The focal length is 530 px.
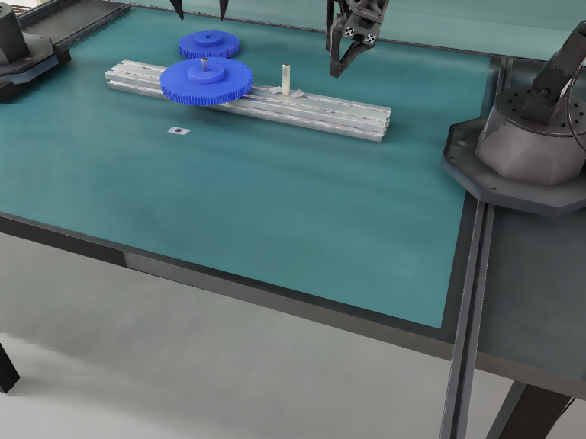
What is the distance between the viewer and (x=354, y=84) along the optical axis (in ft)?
3.173

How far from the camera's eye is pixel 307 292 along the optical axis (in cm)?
58.1

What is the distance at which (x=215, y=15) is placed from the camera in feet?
3.991

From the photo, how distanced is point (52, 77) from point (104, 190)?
0.394 metres

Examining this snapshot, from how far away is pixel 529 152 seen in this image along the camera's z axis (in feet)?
2.137

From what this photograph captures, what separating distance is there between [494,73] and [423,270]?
0.575 metres

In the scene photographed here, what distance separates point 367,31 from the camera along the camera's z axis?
0.680 metres

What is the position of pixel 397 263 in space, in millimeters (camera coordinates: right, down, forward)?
(123, 51, 616)

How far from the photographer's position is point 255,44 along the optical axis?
1104 mm

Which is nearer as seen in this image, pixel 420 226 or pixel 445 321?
pixel 445 321

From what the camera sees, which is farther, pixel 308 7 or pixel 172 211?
pixel 308 7

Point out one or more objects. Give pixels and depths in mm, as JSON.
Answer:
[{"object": "large blue gear", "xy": [192, 84], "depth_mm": 850}, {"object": "silver aluminium rail", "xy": [339, 113], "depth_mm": 835}]

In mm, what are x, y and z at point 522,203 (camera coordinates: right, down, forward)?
(286, -20, 658)

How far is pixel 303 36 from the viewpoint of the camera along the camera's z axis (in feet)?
3.732

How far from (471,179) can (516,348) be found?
0.239 m

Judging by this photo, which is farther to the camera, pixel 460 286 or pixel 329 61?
pixel 329 61

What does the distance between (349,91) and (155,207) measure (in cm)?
43.8

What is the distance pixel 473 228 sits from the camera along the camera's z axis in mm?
666
